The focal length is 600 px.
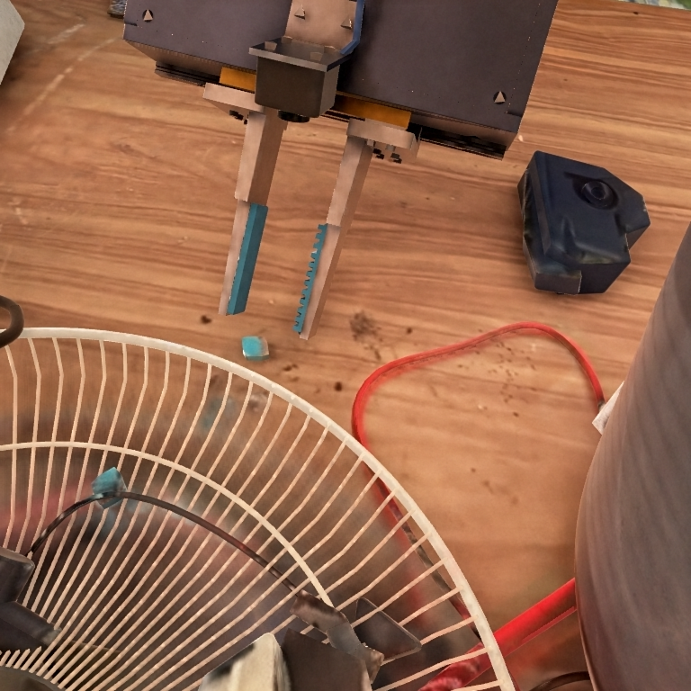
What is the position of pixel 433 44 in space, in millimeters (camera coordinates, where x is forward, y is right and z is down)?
(221, 32, -110)

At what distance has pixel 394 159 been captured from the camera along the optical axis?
26.4 centimetres

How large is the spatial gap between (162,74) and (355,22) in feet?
0.32

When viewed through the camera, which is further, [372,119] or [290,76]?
[372,119]

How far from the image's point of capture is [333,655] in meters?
0.19

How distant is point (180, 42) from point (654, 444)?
219 mm

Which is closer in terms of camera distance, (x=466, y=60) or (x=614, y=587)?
(x=614, y=587)

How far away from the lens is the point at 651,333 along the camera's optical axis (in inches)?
6.55

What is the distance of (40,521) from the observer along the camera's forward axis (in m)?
0.23

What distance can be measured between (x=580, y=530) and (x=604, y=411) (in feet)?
0.15

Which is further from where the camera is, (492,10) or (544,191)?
(544,191)

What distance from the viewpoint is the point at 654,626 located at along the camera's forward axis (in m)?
0.17

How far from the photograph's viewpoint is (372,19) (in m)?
0.22

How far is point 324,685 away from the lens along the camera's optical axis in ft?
0.59

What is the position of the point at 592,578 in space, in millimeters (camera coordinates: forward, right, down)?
(202, 82, 78)

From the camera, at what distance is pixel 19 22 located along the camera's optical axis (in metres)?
0.39

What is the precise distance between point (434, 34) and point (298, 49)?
0.168 feet
